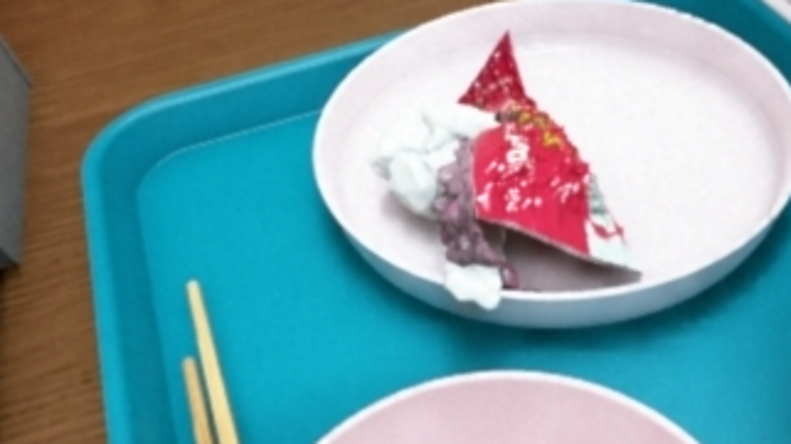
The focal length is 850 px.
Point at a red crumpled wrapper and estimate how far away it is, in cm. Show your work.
Pixel: (533, 149)
Edges: (439, 220), (579, 150)
Size in the image = sqrt((579 - 439)^2 + (220 - 150)^2) = 157 px
Real size: about 5.6 cm
Depth = focal length * real size / size in the image = 850 * 5.6 / 157 = 30.3 cm
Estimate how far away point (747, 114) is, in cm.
34.7
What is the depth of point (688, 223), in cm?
31.2
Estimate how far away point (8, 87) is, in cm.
39.6
